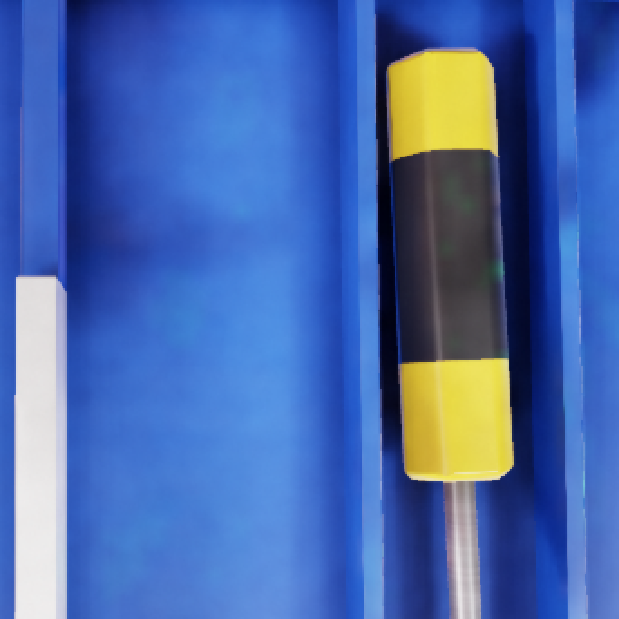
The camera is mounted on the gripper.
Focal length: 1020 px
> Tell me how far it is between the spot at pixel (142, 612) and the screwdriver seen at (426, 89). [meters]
0.087 meters
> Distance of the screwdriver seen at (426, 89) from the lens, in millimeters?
148 millimeters
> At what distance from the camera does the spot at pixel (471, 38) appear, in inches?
6.5 inches
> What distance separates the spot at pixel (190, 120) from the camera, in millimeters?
157 millimeters
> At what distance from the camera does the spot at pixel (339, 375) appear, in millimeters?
158 millimeters
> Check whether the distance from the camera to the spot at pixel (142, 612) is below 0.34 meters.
yes
